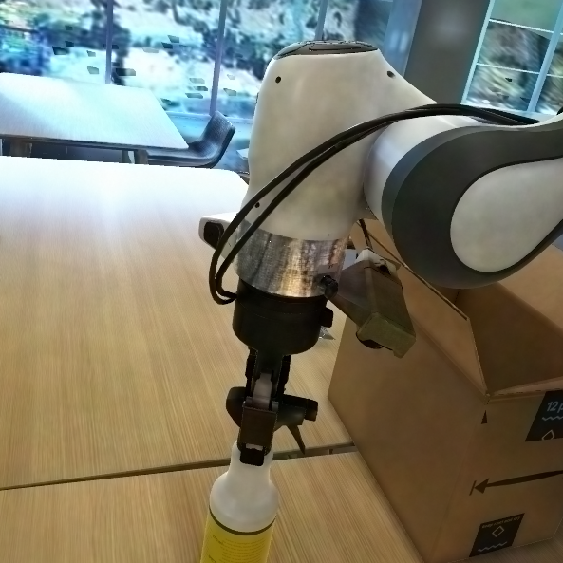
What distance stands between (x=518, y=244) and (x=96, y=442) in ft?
2.193

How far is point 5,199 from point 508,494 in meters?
1.447

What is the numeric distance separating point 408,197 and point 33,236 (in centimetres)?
125.2

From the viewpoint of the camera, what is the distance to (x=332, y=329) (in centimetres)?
119.9

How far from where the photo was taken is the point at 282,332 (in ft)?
1.430

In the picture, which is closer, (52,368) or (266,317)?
(266,317)

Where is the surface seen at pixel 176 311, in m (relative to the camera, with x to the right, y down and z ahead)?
(-0.218, 0.062, 1.160)

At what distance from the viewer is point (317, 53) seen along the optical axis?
35.4cm

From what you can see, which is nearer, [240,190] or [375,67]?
[375,67]

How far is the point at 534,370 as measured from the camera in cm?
80.4

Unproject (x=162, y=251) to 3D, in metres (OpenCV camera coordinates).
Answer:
(-0.302, -0.078, 1.419)

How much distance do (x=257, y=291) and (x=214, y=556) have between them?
295 mm

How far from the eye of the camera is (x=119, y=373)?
94.7 cm

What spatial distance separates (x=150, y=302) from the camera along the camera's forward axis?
1.177m

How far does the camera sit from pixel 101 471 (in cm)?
75.4

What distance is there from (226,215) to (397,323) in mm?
171

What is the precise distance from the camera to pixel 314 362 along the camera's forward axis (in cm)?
107.6

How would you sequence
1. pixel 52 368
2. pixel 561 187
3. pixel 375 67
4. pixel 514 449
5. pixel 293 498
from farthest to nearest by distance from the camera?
1. pixel 52 368
2. pixel 293 498
3. pixel 514 449
4. pixel 375 67
5. pixel 561 187

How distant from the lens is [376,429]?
815 millimetres

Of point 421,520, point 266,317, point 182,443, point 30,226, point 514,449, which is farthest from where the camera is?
point 30,226

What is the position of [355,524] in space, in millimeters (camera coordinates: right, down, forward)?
(97, 317, 744)

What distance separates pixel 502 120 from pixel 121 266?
3.582ft

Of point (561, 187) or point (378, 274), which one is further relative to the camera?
point (378, 274)
